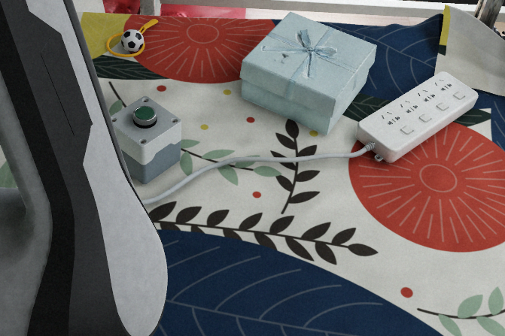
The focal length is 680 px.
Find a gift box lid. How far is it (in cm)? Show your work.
Position in the image: (317, 49)
Endpoints: (260, 42), (358, 83)
Size in pixels = sqrt((358 - 260)**2 + (83 - 42)**2) = 106 px
Physical size ~ 15.4 cm
Depth = focal length * physical size / size in pixels = 680 * 15.4 / 106 = 98.8 cm
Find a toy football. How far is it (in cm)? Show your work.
Position in the image: (135, 39)
Endpoints: (130, 29), (139, 53)
Size in pixels = sqrt((139 - 130)**2 + (53 - 29)**2) = 26 px
Physical size ~ 4.0 cm
Depth = focal length * physical size / size in pixels = 680 * 4.0 / 26 = 104.6 cm
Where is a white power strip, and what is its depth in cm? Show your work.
Position in the image: (423, 118)
Endpoints: (402, 94), (430, 136)
Size in pixels = sqrt((430 - 402)**2 + (136 - 94)**2) = 50 px
Physical size ~ 7.7 cm
Depth = focal length * physical size / size in pixels = 680 * 7.7 / 50 = 104.7 cm
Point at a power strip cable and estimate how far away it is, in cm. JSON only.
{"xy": [317, 157], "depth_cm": 92.5}
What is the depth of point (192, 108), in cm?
99.1
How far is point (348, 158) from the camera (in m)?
0.955
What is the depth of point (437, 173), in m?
0.955
